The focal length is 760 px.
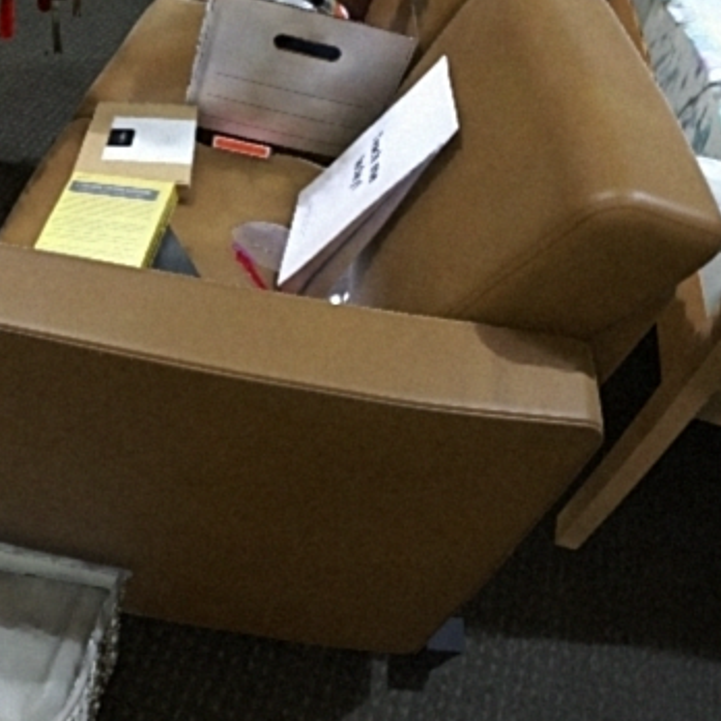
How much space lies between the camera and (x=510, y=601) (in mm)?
1251

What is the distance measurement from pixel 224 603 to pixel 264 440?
38.5 cm

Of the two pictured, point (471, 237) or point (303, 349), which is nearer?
point (303, 349)

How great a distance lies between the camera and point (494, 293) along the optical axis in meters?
0.628

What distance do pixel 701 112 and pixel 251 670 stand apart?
1.206 metres

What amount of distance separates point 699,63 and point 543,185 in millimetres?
924

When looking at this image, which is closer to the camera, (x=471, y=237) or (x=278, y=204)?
(x=471, y=237)

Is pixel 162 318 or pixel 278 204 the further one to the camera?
pixel 278 204

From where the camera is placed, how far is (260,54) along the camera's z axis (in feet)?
3.444

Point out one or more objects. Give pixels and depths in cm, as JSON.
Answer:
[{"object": "white sign", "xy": [320, 241], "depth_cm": 89.3}]

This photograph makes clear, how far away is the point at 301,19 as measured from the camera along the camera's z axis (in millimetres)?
1002

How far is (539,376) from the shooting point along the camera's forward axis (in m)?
0.617

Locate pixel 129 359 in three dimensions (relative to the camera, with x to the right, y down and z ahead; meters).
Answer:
(-0.175, 0.001, 0.554)

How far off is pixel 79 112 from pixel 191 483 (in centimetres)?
79.3

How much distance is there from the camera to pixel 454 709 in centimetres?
111.0

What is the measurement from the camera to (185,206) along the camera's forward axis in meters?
0.985

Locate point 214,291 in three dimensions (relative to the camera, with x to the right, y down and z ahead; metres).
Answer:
(-0.120, -0.057, 0.609)

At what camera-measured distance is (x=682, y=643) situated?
1.254m
